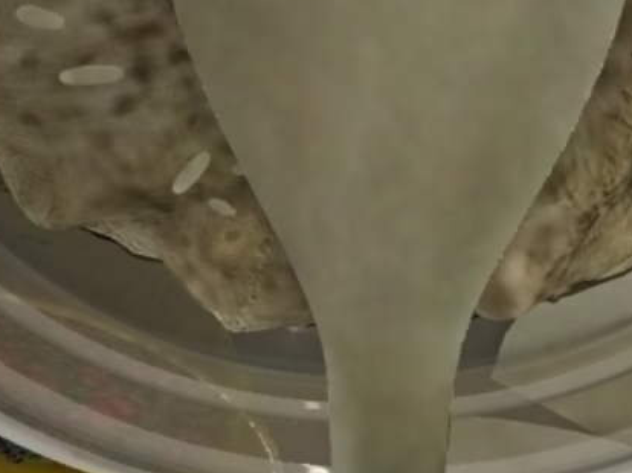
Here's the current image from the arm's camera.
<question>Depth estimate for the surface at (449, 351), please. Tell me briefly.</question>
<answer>77 mm from the camera.</answer>
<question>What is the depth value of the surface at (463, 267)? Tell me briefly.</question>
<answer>Roughly 75 mm.</answer>
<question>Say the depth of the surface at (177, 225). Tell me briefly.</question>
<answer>Roughly 101 mm from the viewpoint.</answer>
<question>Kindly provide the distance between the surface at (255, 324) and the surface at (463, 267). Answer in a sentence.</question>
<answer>I'd say 41 mm.</answer>
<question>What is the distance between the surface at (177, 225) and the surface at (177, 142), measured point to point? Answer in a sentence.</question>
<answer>I get 11 mm.</answer>
